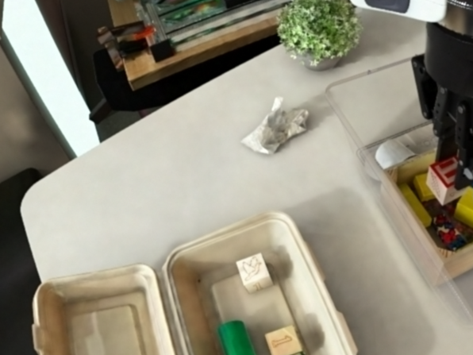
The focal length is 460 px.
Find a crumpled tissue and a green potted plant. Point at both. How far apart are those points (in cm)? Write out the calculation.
Crumpled tissue: at (278, 133), depth ≈ 63.7 cm
Green potted plant: at (313, 28), depth ≈ 64.9 cm
Difference across the image ≈ 16.1 cm
Depth difference = 64.9 - 63.7 = 1.2 cm
Distance = √(difference across the image² + depth difference²) = √(16.1² + 1.2²) = 16.1 cm
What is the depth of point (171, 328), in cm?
43.4
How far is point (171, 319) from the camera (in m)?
0.44
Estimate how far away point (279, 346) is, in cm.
41.9
